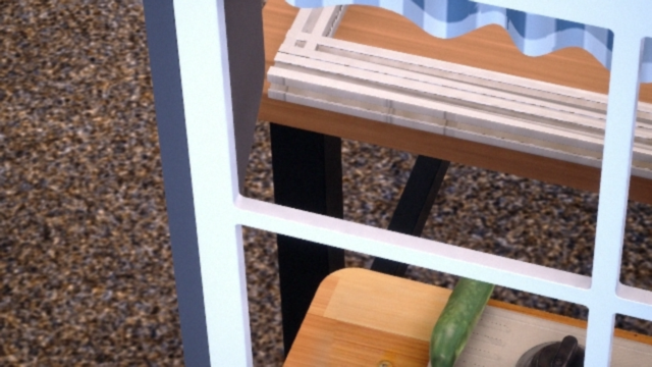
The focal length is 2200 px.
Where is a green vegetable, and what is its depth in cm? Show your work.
Pixel: (447, 336)
Opposite edges: (440, 314), (473, 330)
Span in pixels = sqrt((473 - 440)**2 + (330 - 314)**2) = 37 px
Actual span ~ 1.9 cm
Distance from the camera = focal length * actual span / span in pixels = 2200 * 1.9 / 37 = 113.0 cm
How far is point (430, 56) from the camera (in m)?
1.30
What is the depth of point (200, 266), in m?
0.76
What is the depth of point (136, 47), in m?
2.09
